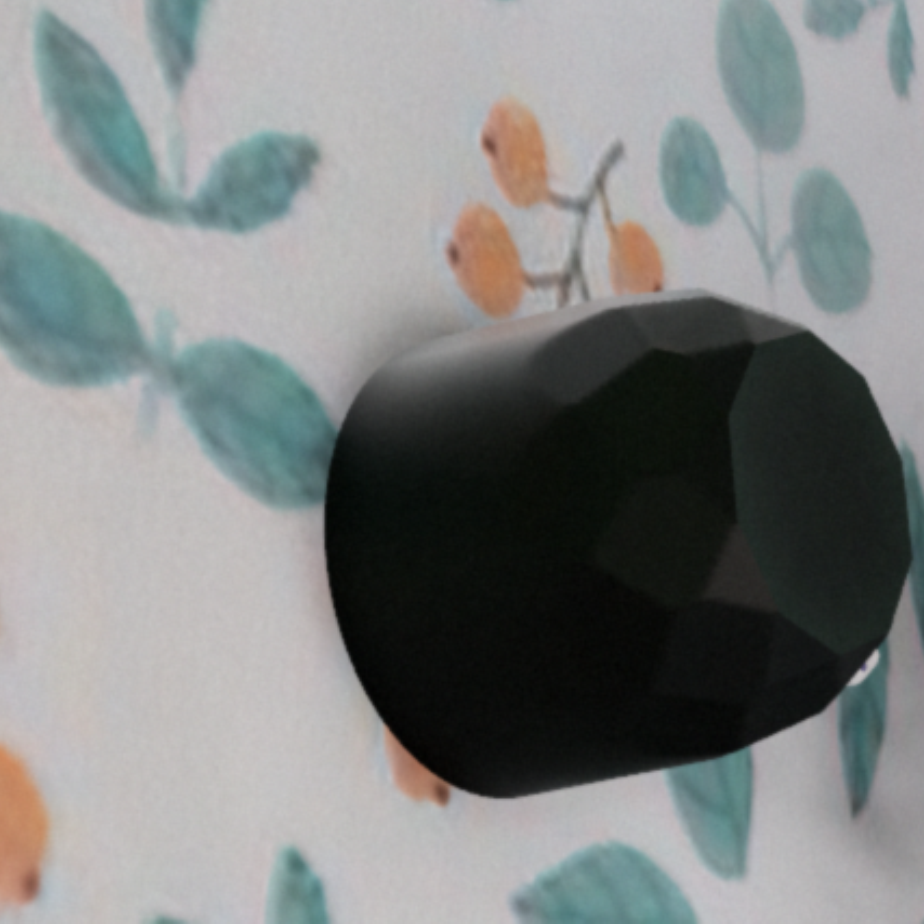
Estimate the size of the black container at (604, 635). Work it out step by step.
Real size ~ 9.0 cm
Edge pixels: (331, 594), (904, 479)
Size in the image = sqrt((904 - 331)**2 + (594 - 479)**2) = 584 px
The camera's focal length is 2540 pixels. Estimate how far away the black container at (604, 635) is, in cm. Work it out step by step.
Depth = focal length * real size / size in the image = 2540 * 9.0 / 584 = 39.1 cm
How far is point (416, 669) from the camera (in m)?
0.38
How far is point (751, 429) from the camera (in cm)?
36.9
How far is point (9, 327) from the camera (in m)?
0.35
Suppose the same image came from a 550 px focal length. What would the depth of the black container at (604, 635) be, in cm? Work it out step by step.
Depth = focal length * real size / size in the image = 550 * 9.0 / 584 = 8.5 cm
